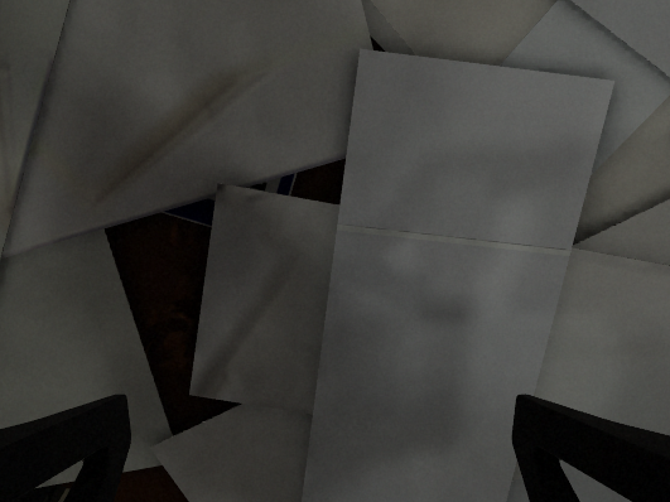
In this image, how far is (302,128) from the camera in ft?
0.74

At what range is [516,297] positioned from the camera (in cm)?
24.0

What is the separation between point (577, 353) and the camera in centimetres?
25.1

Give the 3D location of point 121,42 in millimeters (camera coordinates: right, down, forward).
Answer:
(-81, -79, 215)

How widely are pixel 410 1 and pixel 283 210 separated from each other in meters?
0.09

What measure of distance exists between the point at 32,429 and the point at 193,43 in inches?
6.27

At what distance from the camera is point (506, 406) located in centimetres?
25.5

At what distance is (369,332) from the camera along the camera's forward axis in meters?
0.24

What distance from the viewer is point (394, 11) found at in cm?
21.9

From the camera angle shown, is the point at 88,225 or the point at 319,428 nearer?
the point at 88,225

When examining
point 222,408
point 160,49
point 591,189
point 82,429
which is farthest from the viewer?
point 222,408

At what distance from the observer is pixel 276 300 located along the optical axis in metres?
0.24

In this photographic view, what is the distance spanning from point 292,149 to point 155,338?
0.11 m

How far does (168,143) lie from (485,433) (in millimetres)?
188

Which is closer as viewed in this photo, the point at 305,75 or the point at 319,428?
the point at 305,75

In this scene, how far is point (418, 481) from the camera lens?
265 millimetres

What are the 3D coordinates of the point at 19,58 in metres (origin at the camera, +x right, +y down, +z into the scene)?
(-0.120, -0.073, 0.213)

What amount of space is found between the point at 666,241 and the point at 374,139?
0.429ft

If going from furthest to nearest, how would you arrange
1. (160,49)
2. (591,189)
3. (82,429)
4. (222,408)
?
(222,408) > (591,189) > (160,49) > (82,429)

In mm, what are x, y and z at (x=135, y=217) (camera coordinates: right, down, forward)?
(-83, -14, 234)

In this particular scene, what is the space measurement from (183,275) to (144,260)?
1.8 centimetres

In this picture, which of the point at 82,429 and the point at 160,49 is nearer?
the point at 82,429

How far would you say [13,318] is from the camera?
24.7 centimetres
